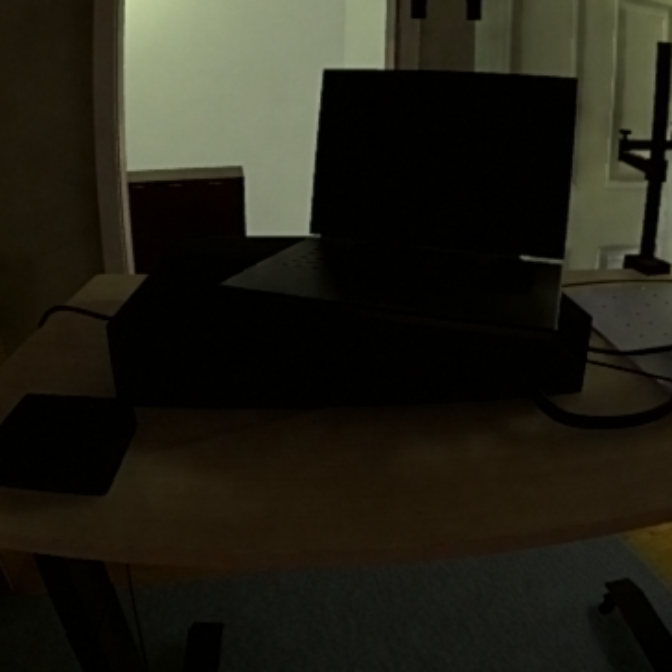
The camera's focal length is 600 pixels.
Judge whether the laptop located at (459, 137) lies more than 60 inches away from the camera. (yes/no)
no
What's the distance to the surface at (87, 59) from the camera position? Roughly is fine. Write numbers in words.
fifty-four inches
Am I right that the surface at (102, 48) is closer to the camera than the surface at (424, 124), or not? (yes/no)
no
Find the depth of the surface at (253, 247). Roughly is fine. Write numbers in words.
thirty-two inches
